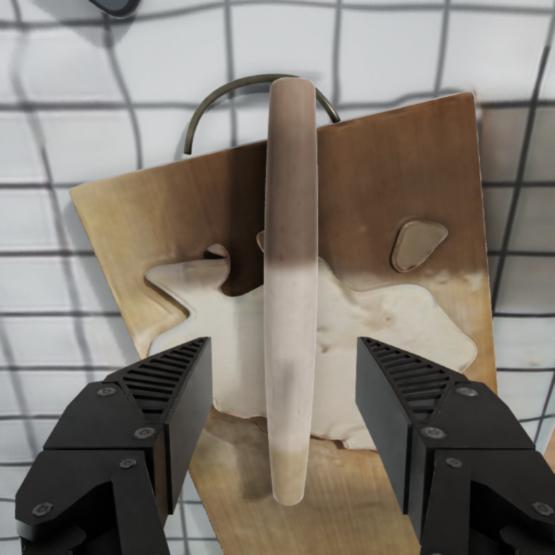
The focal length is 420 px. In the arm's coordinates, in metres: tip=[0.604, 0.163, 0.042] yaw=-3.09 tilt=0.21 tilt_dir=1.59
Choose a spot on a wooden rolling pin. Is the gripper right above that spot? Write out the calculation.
Wooden rolling pin: pixel (290, 243)
Where the gripper would land: (283, 331)
Offset right in the image ≈ 0.002 m
Offset up in the image ≈ 0.043 m
Image right, in the arm's axes = (cos(yaw), sin(yaw)) = (cos(-3.09), sin(-3.09)) = (-0.999, -0.052)
Image up, in the arm's axes = (-sin(yaw), cos(yaw)) = (0.052, -0.999)
Move = offset right × image right + offset up × image up = 0.002 × (-0.999, -0.052) + 0.043 × (0.052, -0.999) = (0.000, -0.043) m
New position = tip + move = (0.604, 0.163) + (0.000, -0.043) = (0.604, 0.120) m
Length of the move = √(0.000² + (-0.043)²) = 0.043 m
Lined up (within 0.02 m)? 0.043 ≥ 0.02, so no
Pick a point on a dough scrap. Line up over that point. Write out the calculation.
Dough scrap: pixel (412, 238)
Where the gripper would land: (283, 331)
Offset right in the image ≈ 0.064 m
Offset up in the image ≈ 0.037 m
Image right, in the arm's axes = (cos(yaw), sin(yaw)) = (cos(-3.09), sin(-3.09)) = (-0.999, -0.052)
Image up, in the arm's axes = (-sin(yaw), cos(yaw)) = (0.052, -0.999)
Move = offset right × image right + offset up × image up = 0.064 × (-0.999, -0.052) + 0.037 × (0.052, -0.999) = (-0.062, -0.040) m
New position = tip + move = (0.604, 0.163) + (-0.062, -0.040) = (0.542, 0.123) m
Length of the move = √((-0.062)² + (-0.040)²) = 0.074 m
Lined up already (within 0.02 m)? 0.074 ≥ 0.02, so no
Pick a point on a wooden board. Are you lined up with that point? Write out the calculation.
Wooden board: pixel (440, 170)
Where the gripper would land: (283, 331)
Offset right in the image ≈ 0.075 m
Offset up in the image ≈ 0.069 m
Image right, in the arm's axes = (cos(yaw), sin(yaw)) = (cos(-3.09), sin(-3.09)) = (-0.999, -0.052)
Image up, in the arm's axes = (-sin(yaw), cos(yaw)) = (0.052, -0.999)
Move = offset right × image right + offset up × image up = 0.075 × (-0.999, -0.052) + 0.069 × (0.052, -0.999) = (-0.071, -0.073) m
New position = tip + move = (0.604, 0.163) + (-0.071, -0.073) = (0.533, 0.090) m
Length of the move = √((-0.071)² + (-0.073)²) = 0.102 m
Lined up (within 0.02 m)? 0.102 ≥ 0.02, so no
